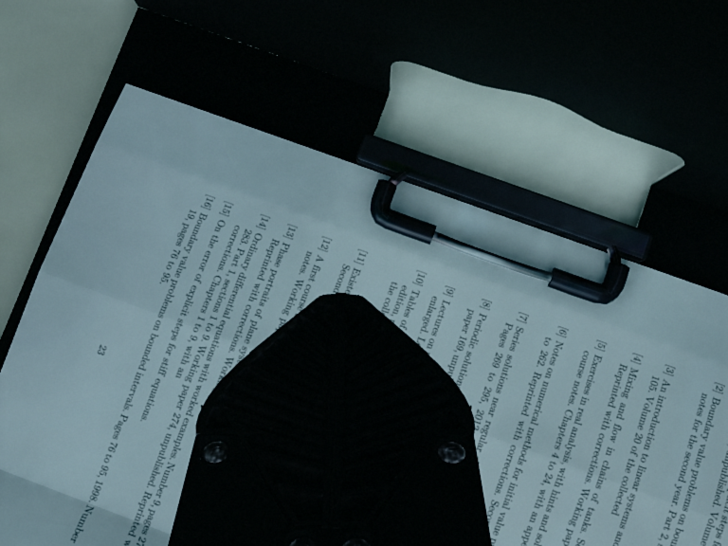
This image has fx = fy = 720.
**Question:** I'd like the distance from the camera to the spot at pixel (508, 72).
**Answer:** The camera is 23.0 centimetres from the spot at pixel (508, 72).

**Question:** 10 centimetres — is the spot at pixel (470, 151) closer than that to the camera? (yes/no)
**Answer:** No.

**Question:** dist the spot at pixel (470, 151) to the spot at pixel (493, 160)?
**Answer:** I get 1.0 centimetres.

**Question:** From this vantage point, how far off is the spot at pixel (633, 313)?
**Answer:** 27.0 centimetres.

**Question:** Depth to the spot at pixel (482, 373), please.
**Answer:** Estimated at 26.5 centimetres.

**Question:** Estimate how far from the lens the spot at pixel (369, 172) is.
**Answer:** I'd say 28.0 centimetres.

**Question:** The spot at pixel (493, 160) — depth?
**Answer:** Somewhere near 28.7 centimetres.

